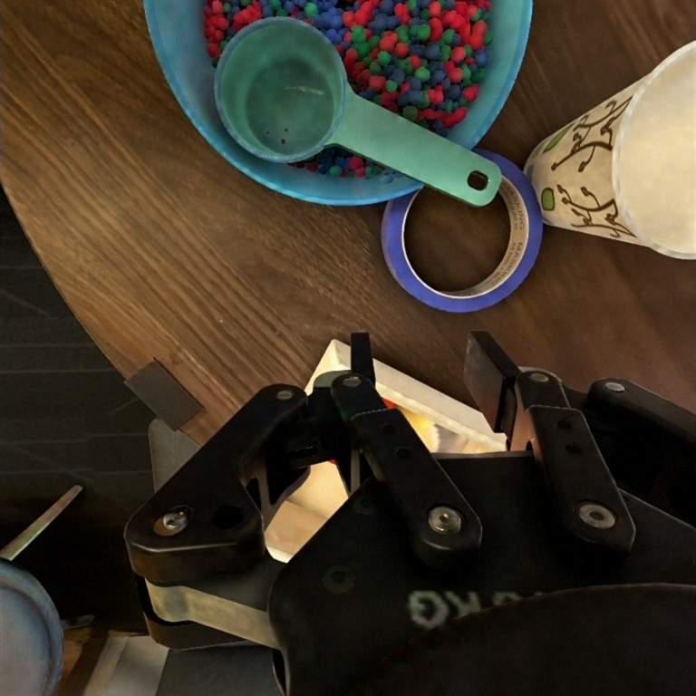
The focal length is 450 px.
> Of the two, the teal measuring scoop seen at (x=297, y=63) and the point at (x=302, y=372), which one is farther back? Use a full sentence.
Of the teal measuring scoop seen at (x=297, y=63) and the point at (x=302, y=372), the one farther from the camera is the point at (x=302, y=372).
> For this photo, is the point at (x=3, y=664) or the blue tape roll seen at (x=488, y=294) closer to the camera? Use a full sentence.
Between the point at (x=3, y=664) and the blue tape roll seen at (x=488, y=294), the one closer to the camera is the blue tape roll seen at (x=488, y=294).
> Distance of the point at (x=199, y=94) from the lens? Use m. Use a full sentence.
The point at (x=199, y=94) has a depth from the camera of 0.219 m.
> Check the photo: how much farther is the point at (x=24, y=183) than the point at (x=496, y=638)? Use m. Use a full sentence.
The camera's distance to the point at (x=24, y=183) is greater than its distance to the point at (x=496, y=638) by 0.228 m.
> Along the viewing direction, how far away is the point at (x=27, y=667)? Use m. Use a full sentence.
The distance from the camera to the point at (x=27, y=667) comes out to 1.050 m.
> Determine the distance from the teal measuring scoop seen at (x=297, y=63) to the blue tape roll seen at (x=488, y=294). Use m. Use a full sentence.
The distance separating the teal measuring scoop seen at (x=297, y=63) and the blue tape roll seen at (x=488, y=294) is roughly 0.170 m.
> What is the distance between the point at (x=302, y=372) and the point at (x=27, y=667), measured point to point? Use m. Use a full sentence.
The distance from the point at (x=302, y=372) to the point at (x=27, y=667) is 1.254 m.
